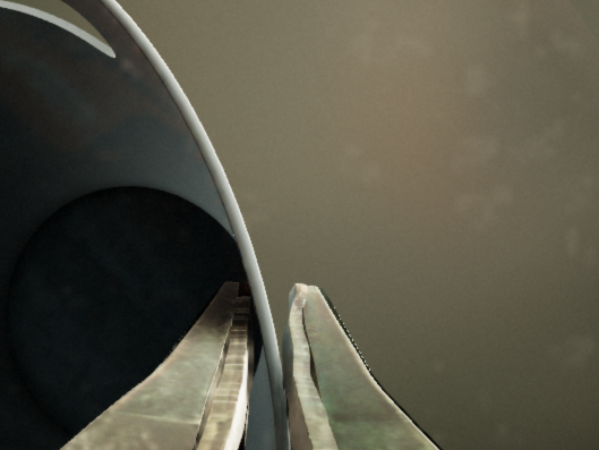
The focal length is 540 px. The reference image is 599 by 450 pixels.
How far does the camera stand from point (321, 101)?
201.2 cm

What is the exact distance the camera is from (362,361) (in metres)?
0.07

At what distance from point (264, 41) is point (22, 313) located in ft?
5.83

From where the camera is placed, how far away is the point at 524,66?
168.4 centimetres

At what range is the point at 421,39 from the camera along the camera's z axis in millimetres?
1762

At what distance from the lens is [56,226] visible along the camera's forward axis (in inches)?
14.02

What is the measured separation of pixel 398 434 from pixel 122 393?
33.0 centimetres

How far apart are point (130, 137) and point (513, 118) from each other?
179.7cm

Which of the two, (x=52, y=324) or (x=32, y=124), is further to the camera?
(x=52, y=324)

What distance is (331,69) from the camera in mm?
1933

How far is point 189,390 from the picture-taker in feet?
0.20

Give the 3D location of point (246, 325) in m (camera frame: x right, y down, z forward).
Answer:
(-0.008, 0.015, 0.080)

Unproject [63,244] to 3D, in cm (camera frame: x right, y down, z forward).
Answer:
(-16.4, 1.4, 35.5)

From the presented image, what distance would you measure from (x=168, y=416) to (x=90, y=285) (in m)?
0.32

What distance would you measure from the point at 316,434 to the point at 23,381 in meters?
0.36

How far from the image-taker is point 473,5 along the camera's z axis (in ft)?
5.38

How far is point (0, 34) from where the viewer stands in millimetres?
144

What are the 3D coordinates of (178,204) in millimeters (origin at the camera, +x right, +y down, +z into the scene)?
(-81, -14, 359)

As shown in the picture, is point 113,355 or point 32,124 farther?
point 113,355

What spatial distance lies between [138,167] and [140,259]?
0.08 metres
